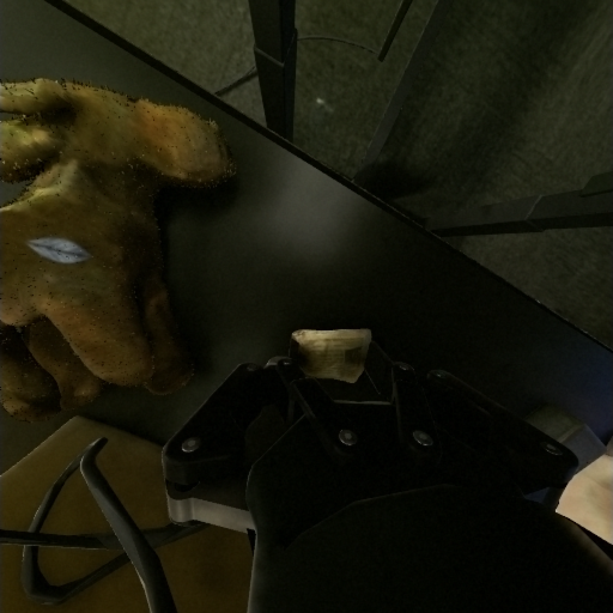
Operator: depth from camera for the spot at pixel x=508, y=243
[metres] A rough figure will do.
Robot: 0.92 m
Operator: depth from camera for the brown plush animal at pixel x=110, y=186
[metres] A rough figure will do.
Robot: 0.11 m
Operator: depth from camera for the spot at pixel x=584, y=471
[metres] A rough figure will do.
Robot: 0.23 m
